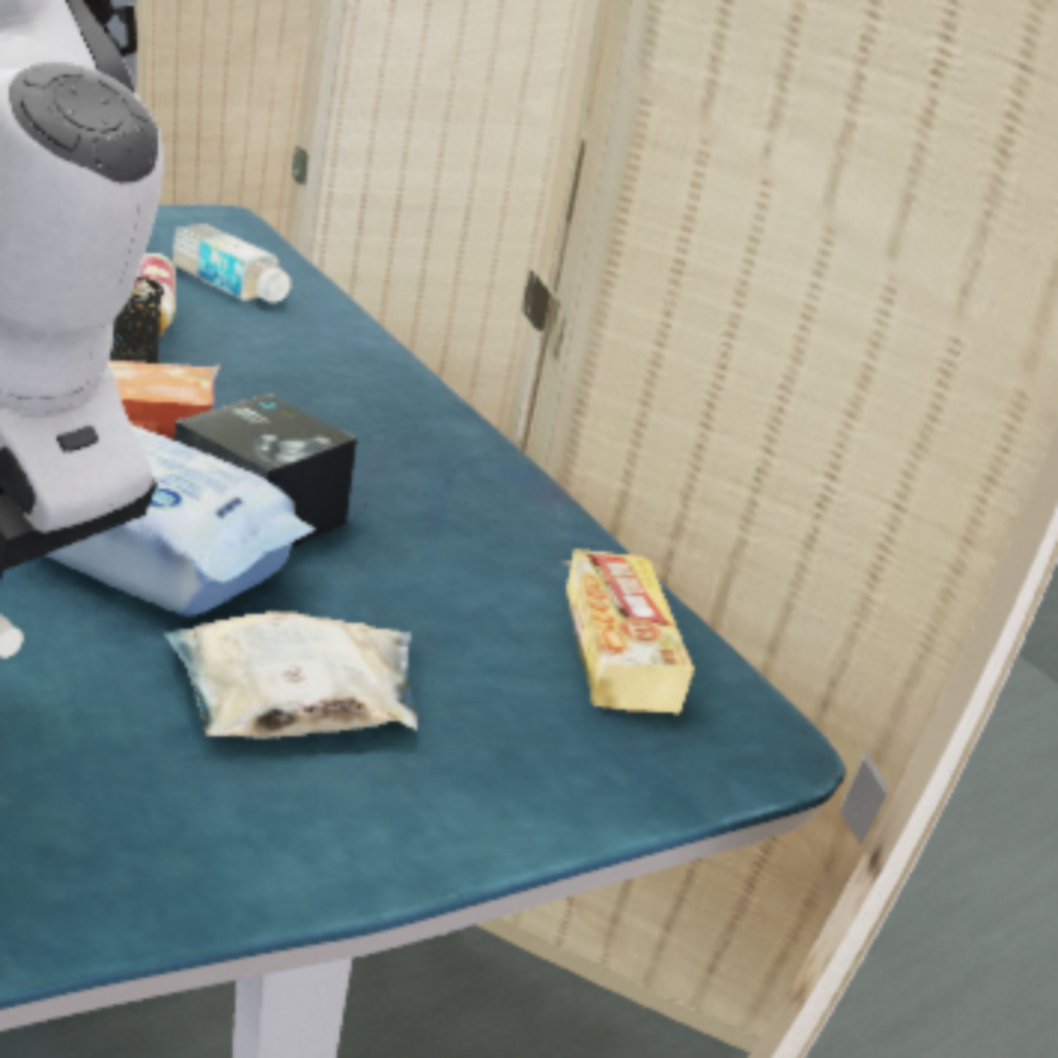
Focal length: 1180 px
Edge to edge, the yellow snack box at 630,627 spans 71 mm.
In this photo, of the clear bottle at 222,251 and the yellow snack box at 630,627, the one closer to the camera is the yellow snack box.
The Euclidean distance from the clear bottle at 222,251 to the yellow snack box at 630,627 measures 817 mm.
